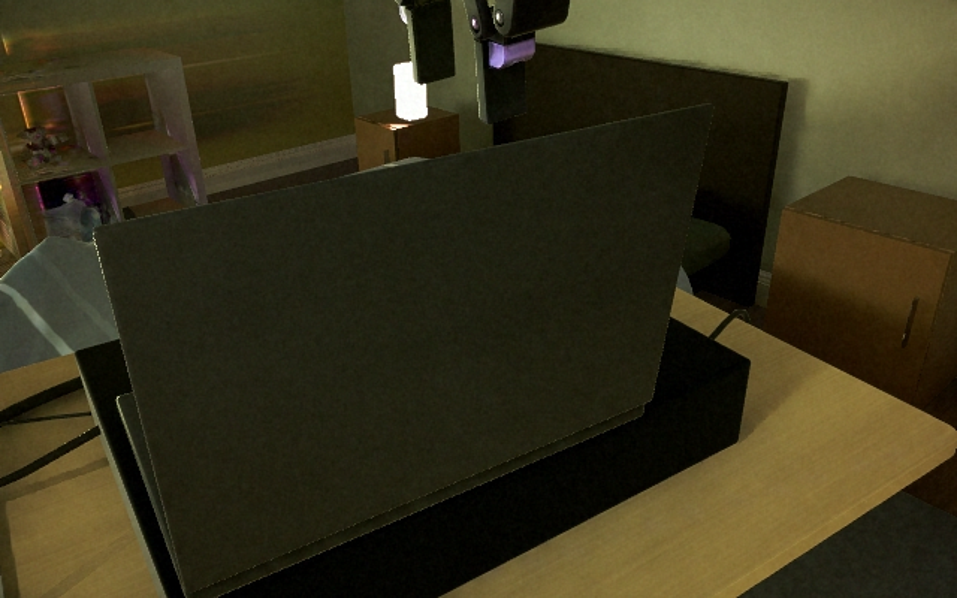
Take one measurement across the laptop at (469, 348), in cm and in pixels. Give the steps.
Real size: about 41.0 cm
Edge pixels: (121, 418), (671, 308)
Apparent size = sqrt((671 - 121)^2 + (418 - 308)^2) = 561 px
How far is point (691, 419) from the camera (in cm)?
65.5
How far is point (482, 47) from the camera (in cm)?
32.7
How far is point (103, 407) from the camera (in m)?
0.63
